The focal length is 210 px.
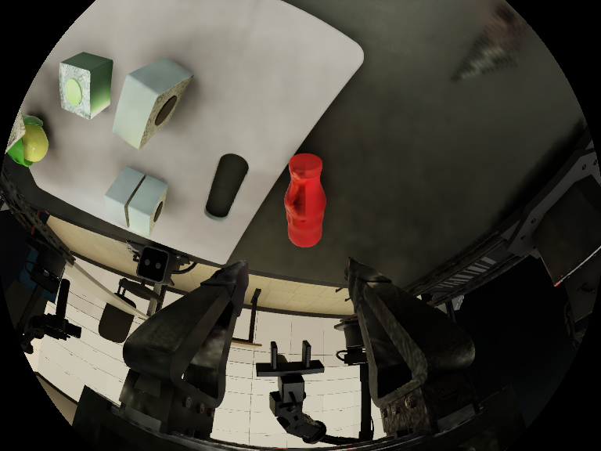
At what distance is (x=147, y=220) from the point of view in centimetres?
12.9

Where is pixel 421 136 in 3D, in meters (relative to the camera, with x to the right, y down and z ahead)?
(0.082, -0.060, 0.118)

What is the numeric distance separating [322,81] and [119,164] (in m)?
0.17

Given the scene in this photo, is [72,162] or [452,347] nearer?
[452,347]

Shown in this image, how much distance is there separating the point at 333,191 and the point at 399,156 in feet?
0.19

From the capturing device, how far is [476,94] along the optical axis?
83mm

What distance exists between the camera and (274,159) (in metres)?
0.13

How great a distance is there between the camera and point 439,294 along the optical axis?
39.1 centimetres

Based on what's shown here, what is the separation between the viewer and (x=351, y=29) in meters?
0.07

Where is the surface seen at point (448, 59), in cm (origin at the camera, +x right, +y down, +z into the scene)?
(8.5, -9.5, 7.1)

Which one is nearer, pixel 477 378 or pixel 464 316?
pixel 477 378

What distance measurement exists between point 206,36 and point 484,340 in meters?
0.60

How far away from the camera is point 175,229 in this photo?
0.657ft

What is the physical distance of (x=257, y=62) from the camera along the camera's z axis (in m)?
0.08

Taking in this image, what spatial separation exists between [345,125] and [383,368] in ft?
0.43

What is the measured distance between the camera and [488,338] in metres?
0.27

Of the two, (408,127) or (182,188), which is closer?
(408,127)
